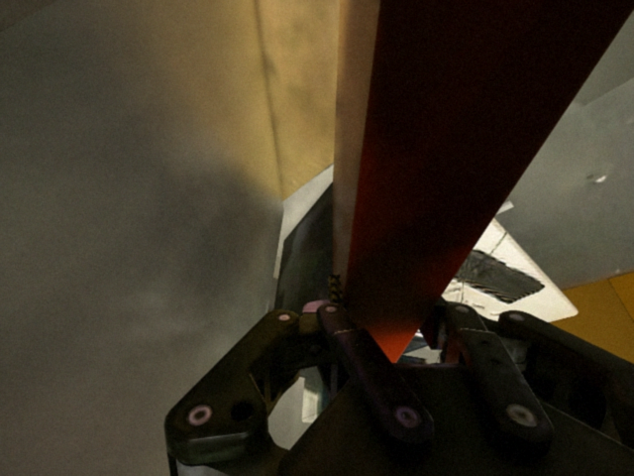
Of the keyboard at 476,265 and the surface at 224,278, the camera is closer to the surface at 224,278.
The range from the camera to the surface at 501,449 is 2.6 inches.
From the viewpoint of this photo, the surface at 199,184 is 8.8 inches away.
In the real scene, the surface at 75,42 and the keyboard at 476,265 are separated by 44.6 inches, point to point.
